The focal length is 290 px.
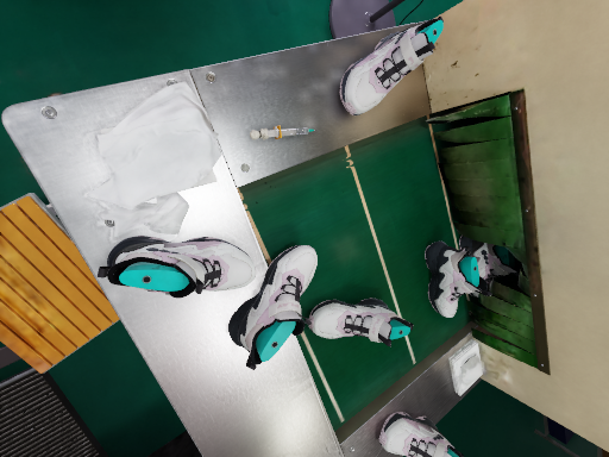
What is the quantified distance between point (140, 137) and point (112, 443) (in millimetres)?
1463

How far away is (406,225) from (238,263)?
551 millimetres

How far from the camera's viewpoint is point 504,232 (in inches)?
32.00

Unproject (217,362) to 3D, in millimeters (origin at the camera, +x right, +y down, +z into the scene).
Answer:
(-193, 295, 650)

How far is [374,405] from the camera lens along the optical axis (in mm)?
929

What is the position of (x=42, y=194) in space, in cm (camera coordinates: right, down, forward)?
(-96.4, -12.5, 108.4)

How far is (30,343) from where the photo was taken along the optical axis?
28.03 inches

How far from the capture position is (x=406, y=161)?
87.0 cm

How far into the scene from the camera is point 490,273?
97.9 cm

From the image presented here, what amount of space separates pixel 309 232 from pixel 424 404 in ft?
2.45

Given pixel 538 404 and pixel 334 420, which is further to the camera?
pixel 538 404

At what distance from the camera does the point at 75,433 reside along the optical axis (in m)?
1.18

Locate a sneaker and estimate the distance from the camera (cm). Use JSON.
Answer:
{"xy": [416, 444], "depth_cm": 87.6}

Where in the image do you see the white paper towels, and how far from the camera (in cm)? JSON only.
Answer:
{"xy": [142, 160], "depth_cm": 51.6}

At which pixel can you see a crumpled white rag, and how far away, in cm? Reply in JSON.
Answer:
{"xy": [174, 211], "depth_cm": 54.5}

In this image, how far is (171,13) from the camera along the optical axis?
1.20 m

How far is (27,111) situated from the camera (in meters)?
0.46

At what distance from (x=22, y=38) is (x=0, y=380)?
4.023ft

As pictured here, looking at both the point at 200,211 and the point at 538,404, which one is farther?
the point at 538,404

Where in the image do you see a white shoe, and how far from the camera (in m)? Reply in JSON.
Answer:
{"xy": [344, 320], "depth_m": 0.751}

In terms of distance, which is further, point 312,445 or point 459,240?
point 459,240
